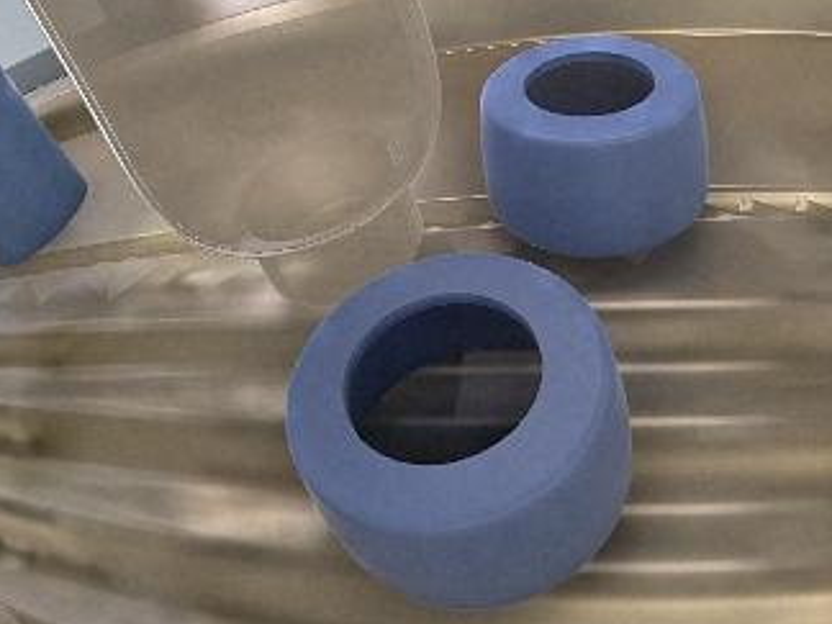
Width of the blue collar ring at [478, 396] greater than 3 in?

no

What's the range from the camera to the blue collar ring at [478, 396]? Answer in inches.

2.7 in

